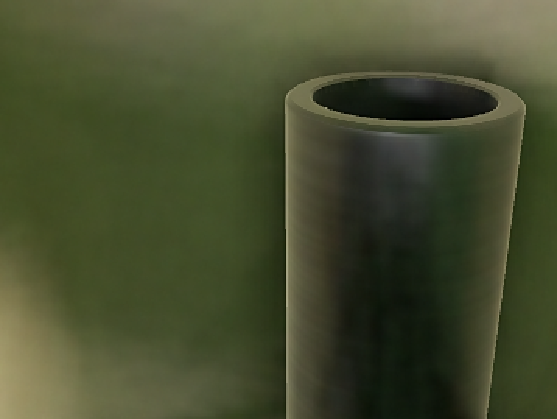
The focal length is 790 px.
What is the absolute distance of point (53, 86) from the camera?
0.126 metres

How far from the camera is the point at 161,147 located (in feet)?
0.421

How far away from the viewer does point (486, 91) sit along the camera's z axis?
0.360ft

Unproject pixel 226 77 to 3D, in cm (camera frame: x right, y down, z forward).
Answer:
(-0.8, -2.0, 12.3)

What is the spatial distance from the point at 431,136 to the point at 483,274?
0.022 m

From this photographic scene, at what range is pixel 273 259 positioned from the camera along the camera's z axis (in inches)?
5.29

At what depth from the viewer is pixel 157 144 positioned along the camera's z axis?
12.8 cm

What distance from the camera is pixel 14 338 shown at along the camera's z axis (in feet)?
0.471

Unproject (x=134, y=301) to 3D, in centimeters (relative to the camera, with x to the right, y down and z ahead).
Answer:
(-2.5, 1.6, 13.9)

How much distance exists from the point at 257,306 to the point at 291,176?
0.039 meters

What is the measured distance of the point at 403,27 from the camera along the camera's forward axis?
0.390ft

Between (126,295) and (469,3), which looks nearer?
(469,3)

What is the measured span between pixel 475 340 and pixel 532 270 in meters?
0.032

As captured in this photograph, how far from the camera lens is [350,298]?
10.2 cm

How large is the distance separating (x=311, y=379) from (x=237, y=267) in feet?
0.100

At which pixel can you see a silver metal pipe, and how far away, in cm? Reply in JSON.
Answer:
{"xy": [355, 402], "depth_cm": 10.8}

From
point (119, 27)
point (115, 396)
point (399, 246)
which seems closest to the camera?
point (399, 246)

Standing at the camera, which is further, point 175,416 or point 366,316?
point 175,416
